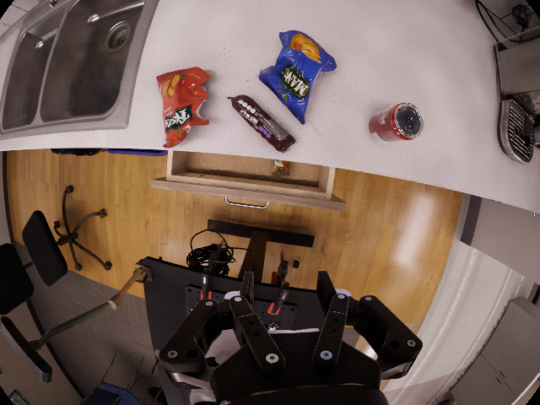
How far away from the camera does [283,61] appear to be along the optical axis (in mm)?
317

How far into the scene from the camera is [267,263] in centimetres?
134.9

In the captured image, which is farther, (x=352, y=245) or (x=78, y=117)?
(x=352, y=245)

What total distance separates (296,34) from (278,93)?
0.336 feet

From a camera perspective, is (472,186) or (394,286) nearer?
(472,186)

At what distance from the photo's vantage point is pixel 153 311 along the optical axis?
58.5 cm

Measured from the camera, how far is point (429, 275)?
53.06 inches

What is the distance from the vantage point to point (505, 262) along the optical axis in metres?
0.80

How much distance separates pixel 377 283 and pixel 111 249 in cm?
194.7

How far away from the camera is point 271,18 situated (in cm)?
33.6

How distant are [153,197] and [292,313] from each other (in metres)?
1.14

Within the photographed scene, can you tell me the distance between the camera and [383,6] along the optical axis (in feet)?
1.03

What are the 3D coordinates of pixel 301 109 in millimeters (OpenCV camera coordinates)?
(51, -149, 337)

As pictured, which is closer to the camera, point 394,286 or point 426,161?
point 426,161

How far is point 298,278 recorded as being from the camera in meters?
1.36

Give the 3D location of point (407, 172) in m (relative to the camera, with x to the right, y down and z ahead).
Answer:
(0.273, -0.059, 0.385)

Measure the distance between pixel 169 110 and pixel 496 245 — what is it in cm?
180.5

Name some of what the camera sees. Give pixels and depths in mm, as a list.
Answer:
- drip tray grid [513,132]: 305 mm
- small dark snack wrapper [262,126]: 360 mm
- red soda can [411,119]: 270 mm
- red chip bag [185,98]: 325 mm
- swivel chair [49,251]: 885 mm
- blue chip bag [295,62]: 289 mm
